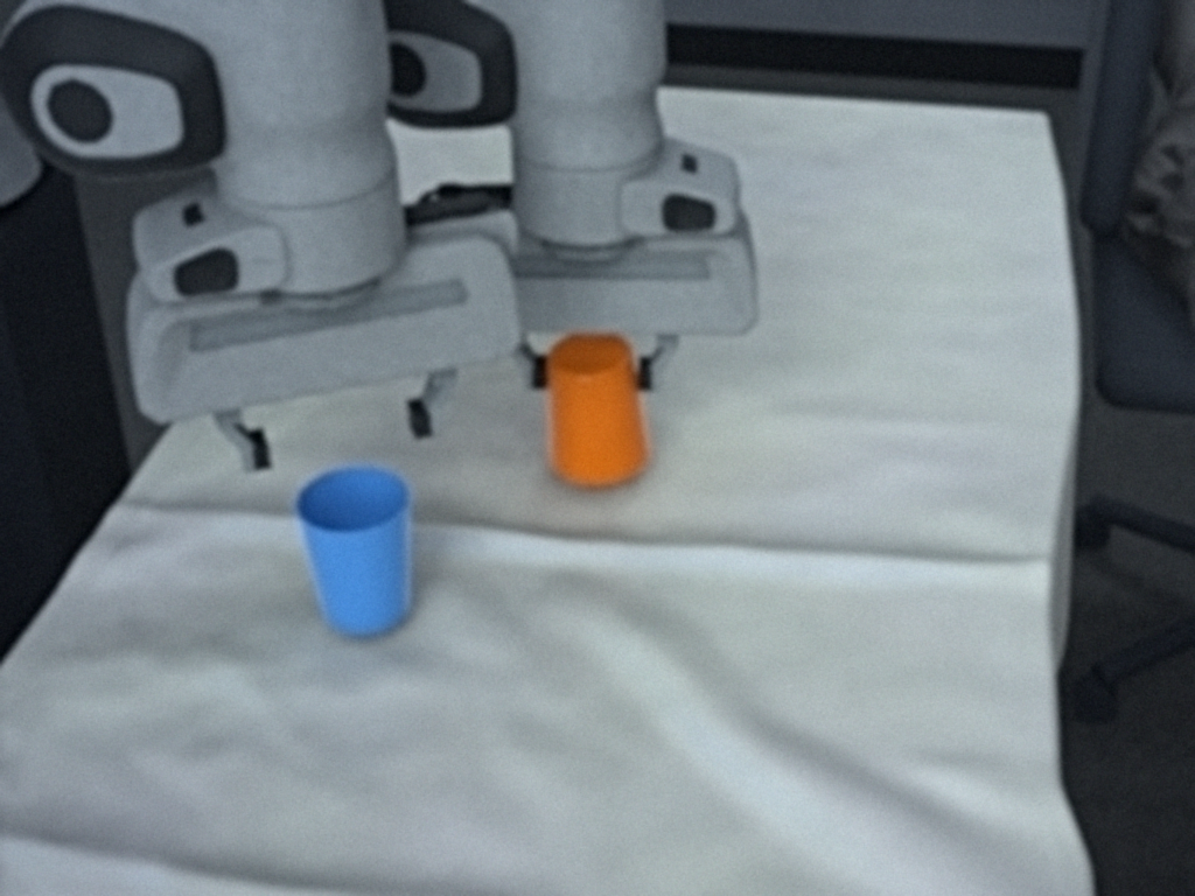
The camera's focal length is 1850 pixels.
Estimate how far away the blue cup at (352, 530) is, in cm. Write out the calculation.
Real span ≈ 9.5 cm
Endpoints: (352, 466), (352, 634)
Span in the image = 634 − 466 = 168 px
Depth = focal length × real span ÷ span in the image = 1850 × 9.5 ÷ 168 = 104.6 cm
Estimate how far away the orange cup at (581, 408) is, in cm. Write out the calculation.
Real span ≈ 5.9 cm
Endpoints: (548, 410), (642, 407)
Span in the image = √((642 − 548)² + (410 − 407)²) = 94 px
Depth = focal length × real span ÷ span in the image = 1850 × 5.9 ÷ 94 = 116.1 cm
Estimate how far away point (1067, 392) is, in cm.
125.5
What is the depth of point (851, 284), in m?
1.382
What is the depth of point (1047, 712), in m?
0.995
